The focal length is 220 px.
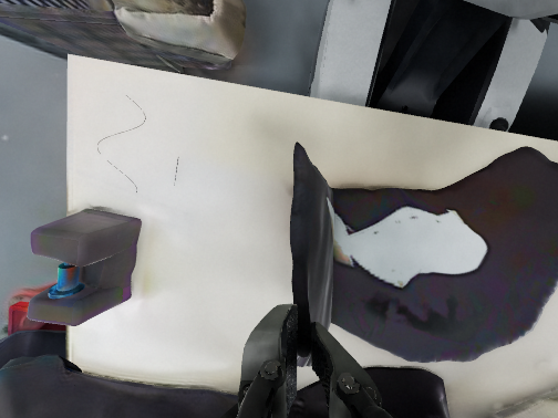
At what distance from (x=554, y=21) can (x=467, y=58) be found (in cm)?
15.9

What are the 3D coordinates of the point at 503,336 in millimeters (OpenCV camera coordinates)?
(336, 187, 315)

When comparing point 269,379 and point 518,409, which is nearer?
point 269,379

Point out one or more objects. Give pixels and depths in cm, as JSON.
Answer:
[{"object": "black garment", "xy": [376, 271], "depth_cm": 29.3}, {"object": "grey-purple holder", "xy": [76, 296], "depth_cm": 27.3}]

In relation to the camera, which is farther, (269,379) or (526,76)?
(526,76)

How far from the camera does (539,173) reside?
10.34 inches

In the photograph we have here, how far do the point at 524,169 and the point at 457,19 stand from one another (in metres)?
0.452

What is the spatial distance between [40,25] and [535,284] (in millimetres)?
1269

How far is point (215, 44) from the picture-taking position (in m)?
0.557

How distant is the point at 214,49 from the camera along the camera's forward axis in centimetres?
56.6

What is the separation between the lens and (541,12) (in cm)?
21.3

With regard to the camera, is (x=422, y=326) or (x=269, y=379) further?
(x=422, y=326)

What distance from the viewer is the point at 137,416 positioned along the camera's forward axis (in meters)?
0.333

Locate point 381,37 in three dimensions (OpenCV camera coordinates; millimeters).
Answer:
(268, -445, 520)

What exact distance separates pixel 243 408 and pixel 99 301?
29.5 cm

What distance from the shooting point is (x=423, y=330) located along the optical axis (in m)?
0.318

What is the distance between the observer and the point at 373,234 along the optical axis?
28.2cm

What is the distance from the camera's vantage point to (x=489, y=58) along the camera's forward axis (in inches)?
20.74
